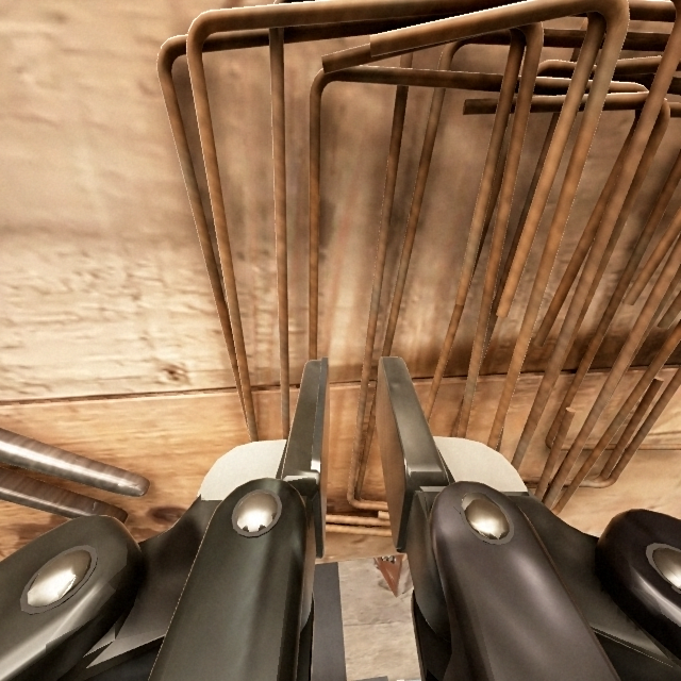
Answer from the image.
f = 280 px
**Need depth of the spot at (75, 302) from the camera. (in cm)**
11.1 cm.

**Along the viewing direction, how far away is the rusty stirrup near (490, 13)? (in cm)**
6.5 cm.

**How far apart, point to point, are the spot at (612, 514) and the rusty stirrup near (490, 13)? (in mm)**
300 mm.

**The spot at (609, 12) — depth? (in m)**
0.062 m.

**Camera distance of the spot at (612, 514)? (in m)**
0.209 m.

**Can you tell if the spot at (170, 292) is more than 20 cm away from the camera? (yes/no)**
No.

